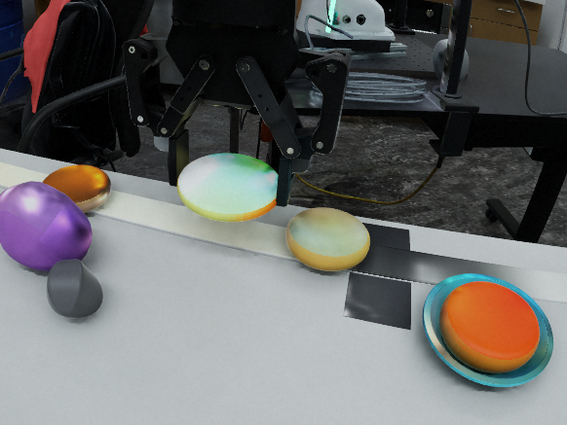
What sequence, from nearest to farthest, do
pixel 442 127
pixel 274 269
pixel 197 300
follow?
pixel 197 300 < pixel 274 269 < pixel 442 127

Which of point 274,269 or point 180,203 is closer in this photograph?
point 274,269

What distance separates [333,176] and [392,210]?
32.8 cm

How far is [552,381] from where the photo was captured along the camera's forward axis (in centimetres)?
23.6

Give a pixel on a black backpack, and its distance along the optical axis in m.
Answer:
(88,31), 0.898 m

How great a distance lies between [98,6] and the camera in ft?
3.144

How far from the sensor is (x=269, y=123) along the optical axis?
247 millimetres

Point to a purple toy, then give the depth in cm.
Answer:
(38, 242), 25.0 cm

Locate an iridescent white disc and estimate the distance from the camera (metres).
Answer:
(238, 198), 0.277 metres

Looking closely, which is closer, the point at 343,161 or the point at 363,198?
the point at 363,198

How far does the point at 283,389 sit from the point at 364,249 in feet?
0.391

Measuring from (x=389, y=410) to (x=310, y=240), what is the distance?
130mm

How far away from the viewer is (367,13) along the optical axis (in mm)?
828

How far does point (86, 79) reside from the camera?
0.946 meters

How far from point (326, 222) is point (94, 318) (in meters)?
0.178

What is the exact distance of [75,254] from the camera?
10.48 inches

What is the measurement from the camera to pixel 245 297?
287 millimetres

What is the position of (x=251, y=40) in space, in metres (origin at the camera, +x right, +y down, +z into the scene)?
(-0.016, -0.096, 0.227)

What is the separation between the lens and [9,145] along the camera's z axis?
1.075m

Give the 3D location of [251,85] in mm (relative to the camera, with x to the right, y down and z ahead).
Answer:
(-17, -72, 236)
